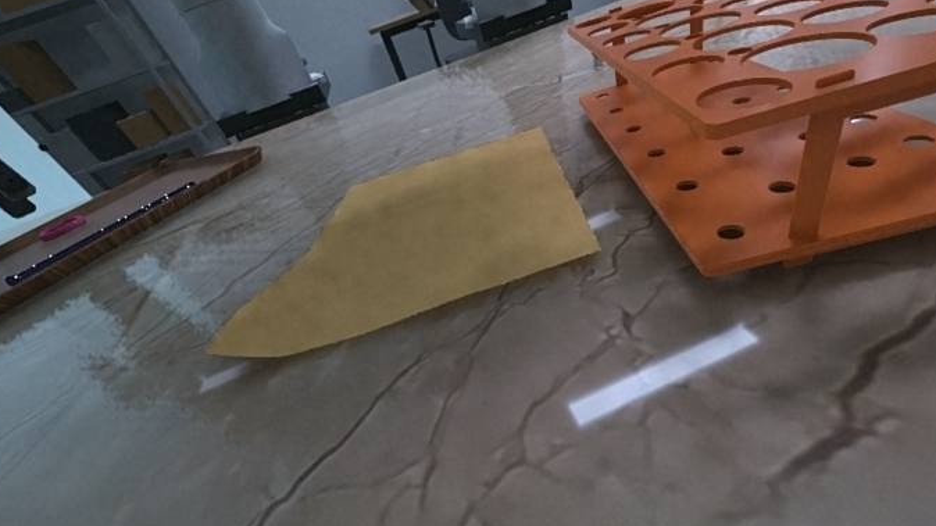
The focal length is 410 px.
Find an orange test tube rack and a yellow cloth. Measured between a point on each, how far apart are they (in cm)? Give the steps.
Orange test tube rack: at (764, 217), depth ≈ 12.9 cm
Yellow cloth: at (358, 257), depth ≈ 20.6 cm
Gap in the image plane ≈ 15.7 cm
Depth gap = 20.6 − 12.9 = 7.7 cm
Distance = √(gap in the image plane² + depth gap²) = √(15.7² + 7.7²) = 17.5 cm
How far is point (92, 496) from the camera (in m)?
0.13
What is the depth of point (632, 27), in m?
0.20
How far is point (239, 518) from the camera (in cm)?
11.1
